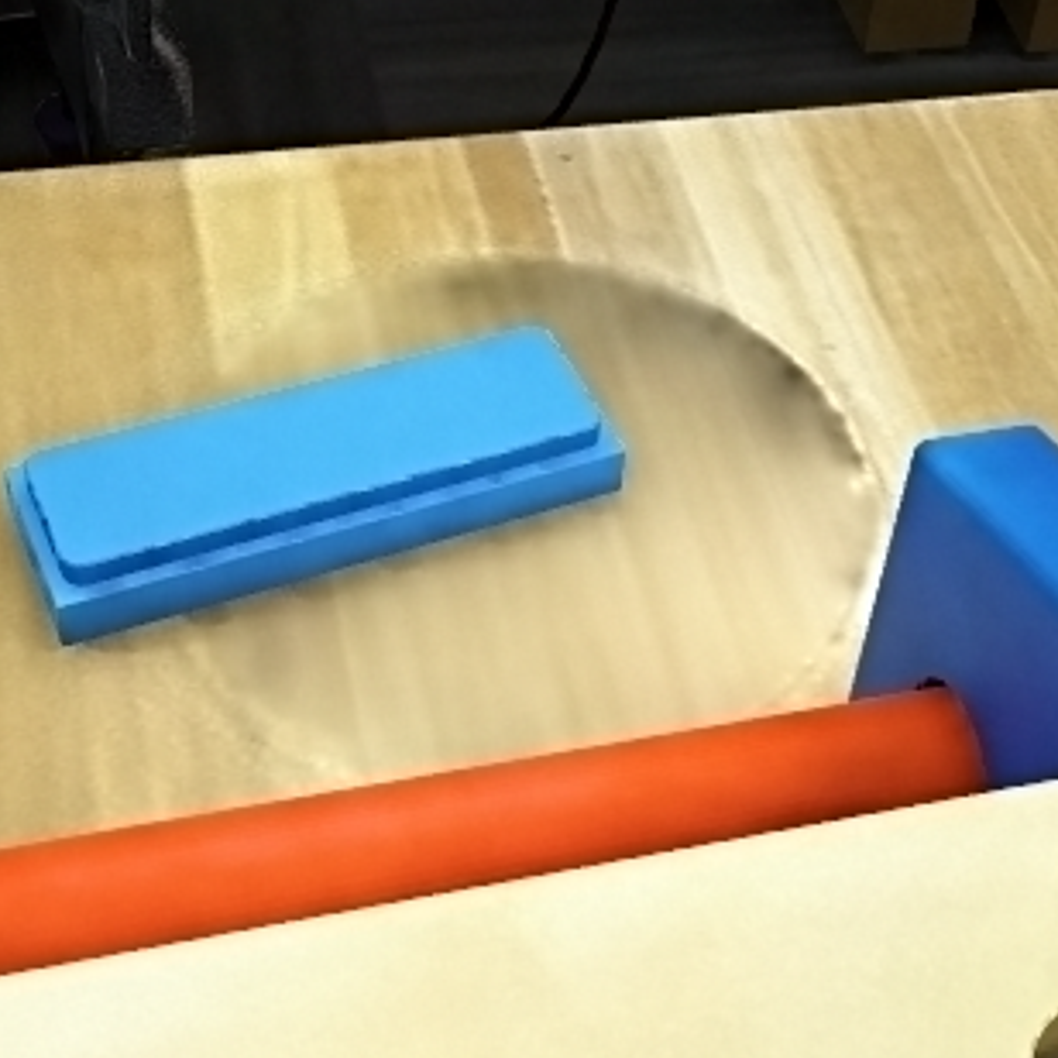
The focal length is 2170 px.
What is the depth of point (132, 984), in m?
0.159
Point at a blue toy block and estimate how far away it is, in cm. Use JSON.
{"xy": [527, 448], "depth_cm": 35.1}
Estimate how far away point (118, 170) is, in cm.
41.4
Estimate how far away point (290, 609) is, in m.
0.343
